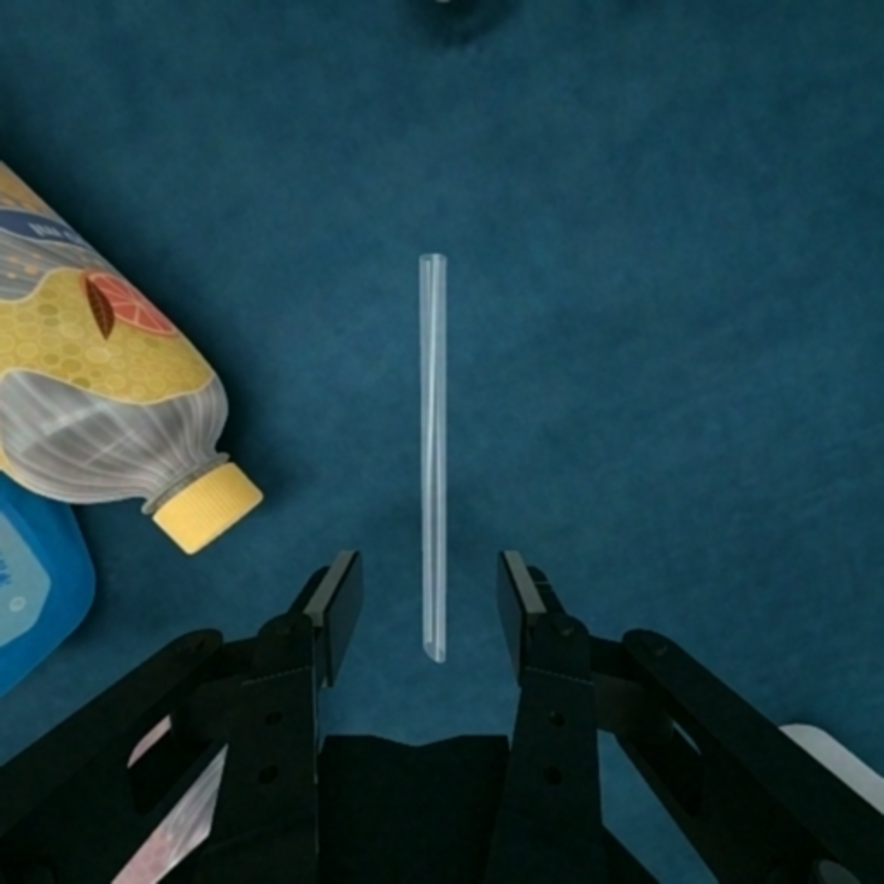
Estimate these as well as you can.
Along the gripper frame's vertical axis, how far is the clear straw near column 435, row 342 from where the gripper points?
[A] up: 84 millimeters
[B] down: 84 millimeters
A
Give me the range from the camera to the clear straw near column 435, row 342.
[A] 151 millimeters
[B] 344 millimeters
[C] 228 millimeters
A
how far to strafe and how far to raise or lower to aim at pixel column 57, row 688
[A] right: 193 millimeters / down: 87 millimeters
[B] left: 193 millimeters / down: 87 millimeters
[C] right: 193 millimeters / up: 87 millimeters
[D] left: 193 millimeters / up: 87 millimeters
B
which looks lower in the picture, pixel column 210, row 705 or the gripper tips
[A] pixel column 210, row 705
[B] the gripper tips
A
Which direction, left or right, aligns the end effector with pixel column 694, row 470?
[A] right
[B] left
A
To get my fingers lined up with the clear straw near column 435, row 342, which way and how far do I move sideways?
Right: 2 millimeters
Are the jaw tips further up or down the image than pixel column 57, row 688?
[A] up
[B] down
A
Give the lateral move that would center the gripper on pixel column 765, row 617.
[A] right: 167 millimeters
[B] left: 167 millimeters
A
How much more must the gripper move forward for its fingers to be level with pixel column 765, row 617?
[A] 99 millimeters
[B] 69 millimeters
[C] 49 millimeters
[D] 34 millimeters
C
